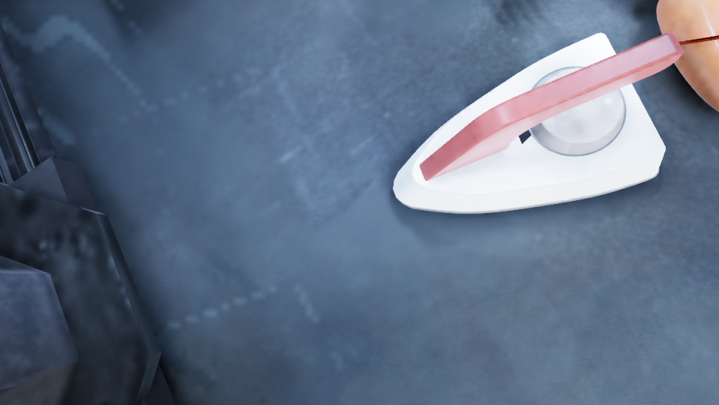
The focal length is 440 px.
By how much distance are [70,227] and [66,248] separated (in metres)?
0.012

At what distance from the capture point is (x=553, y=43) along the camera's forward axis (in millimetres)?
243

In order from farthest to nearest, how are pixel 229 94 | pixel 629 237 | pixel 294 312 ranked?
pixel 229 94
pixel 294 312
pixel 629 237

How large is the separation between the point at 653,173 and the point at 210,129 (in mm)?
246

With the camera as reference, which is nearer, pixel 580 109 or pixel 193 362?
pixel 580 109

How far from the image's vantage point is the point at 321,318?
0.247 metres

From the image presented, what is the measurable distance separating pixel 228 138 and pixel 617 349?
0.796ft

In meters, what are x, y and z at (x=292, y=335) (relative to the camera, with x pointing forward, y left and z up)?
(0.249, 0.038, -0.075)

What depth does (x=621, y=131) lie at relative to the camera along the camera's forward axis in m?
0.202

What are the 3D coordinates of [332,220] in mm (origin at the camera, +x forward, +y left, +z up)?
(254, 16, -11)

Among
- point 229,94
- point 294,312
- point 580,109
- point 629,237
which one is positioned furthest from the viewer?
point 229,94

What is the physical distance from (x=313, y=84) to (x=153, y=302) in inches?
6.54

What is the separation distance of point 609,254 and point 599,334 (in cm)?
3.9

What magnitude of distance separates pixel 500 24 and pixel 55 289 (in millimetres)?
288

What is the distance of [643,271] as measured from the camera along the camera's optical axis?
21.8 centimetres

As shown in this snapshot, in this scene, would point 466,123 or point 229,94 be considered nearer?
point 466,123

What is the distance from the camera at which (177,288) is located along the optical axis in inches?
10.52

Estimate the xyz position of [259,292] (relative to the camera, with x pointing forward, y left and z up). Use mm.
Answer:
(256, 58, -53)

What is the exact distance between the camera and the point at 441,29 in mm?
257

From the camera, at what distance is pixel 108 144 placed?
0.960ft

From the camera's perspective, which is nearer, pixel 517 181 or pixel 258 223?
pixel 517 181

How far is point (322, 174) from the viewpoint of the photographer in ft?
0.850

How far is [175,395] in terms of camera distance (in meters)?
0.257
